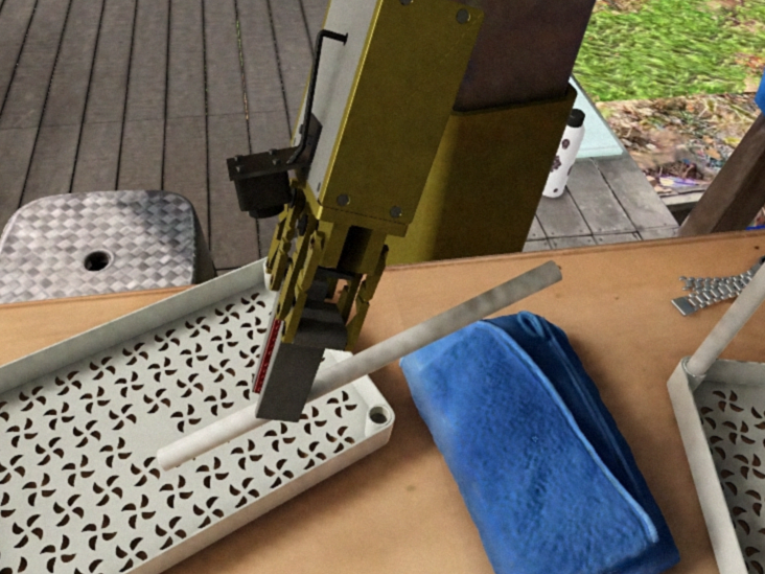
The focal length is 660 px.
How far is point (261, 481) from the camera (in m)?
0.42
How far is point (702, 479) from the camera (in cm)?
41.8
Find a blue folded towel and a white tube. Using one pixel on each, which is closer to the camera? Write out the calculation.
Blue folded towel: at (532, 504), depth ≈ 38.1 cm
White tube: at (532, 278), depth ≈ 34.6 cm
Depths: 34.6 < 38.1
Closer: white tube
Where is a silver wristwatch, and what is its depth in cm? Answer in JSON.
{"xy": [723, 287], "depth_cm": 53.9}
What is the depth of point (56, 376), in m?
0.46
